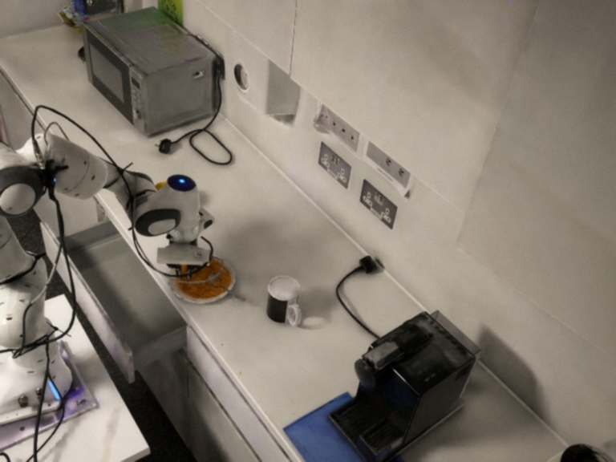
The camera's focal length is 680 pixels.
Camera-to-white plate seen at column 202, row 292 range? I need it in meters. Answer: Around 1.89m
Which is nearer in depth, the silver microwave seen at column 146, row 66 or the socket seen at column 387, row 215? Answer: The socket
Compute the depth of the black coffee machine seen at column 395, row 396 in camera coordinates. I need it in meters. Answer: Around 1.52m
